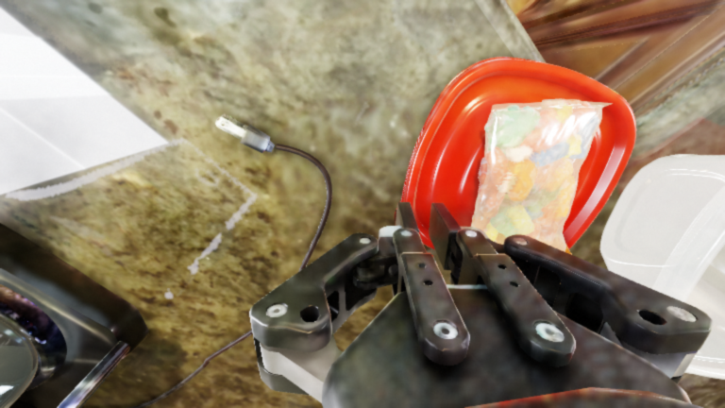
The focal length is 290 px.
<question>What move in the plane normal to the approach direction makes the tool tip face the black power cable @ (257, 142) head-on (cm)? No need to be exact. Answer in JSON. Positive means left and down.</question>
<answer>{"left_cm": 11, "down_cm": -4}</answer>
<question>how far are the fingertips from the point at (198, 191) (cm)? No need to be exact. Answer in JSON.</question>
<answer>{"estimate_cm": 18}</answer>
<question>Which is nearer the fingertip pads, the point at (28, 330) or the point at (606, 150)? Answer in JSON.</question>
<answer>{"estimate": "point at (606, 150)"}</answer>
